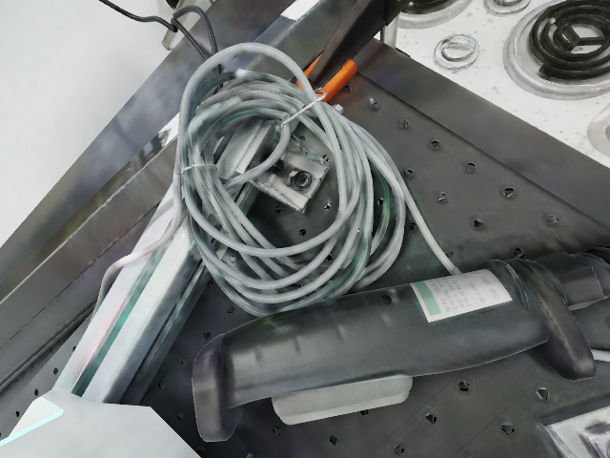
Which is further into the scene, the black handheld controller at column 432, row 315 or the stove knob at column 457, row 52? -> stove knob
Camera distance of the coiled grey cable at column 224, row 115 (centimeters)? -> 14
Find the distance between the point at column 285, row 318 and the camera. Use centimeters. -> 13
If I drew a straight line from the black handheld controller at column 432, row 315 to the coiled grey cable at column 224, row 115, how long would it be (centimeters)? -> 15
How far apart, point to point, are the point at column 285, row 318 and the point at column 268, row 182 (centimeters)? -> 9
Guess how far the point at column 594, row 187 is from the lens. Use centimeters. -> 15
